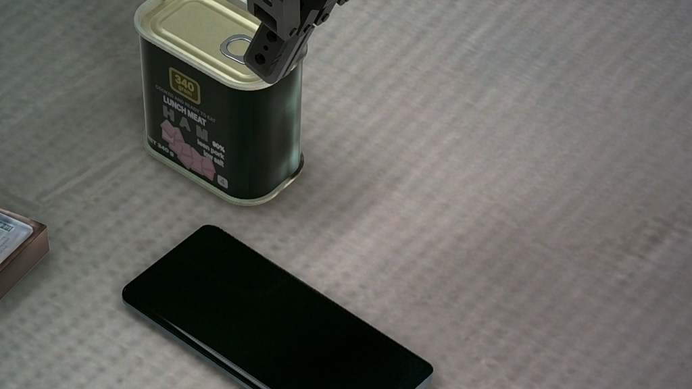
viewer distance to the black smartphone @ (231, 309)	4 feet
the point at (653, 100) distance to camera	4 feet
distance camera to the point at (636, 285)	4 feet
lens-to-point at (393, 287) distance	4 feet
